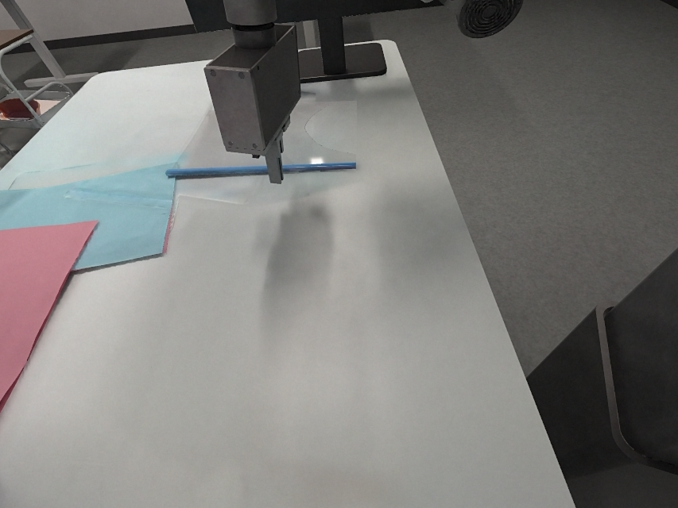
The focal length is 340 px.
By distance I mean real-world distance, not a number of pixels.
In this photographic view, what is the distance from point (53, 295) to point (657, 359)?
0.629 m

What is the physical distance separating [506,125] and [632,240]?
0.903 m

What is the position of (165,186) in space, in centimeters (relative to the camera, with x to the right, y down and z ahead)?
(-28.2, -11.0, 54.9)

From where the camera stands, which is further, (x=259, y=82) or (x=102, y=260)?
(x=102, y=260)

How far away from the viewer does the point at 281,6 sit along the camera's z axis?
629mm

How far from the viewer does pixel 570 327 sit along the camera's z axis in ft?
3.681

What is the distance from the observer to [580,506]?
0.451 m

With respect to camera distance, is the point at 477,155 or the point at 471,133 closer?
the point at 477,155

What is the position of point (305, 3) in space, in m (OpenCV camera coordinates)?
(-0.062, -0.466, 0.625)

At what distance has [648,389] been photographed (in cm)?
27.2

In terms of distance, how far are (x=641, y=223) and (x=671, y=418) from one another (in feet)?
4.978

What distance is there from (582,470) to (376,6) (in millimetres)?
763

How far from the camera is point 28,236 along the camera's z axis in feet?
1.638

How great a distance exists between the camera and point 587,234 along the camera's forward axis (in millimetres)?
1359

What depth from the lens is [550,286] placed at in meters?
1.224

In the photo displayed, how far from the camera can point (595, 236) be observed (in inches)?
53.06

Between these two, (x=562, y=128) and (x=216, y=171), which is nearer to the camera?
(x=216, y=171)

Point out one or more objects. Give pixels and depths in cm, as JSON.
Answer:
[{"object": "blue slide bar", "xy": [238, 170], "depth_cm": 55.0}, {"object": "trolley", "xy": [0, 39], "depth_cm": 148.6}, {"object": "light blue sheet", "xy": [122, 223], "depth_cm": 50.1}]
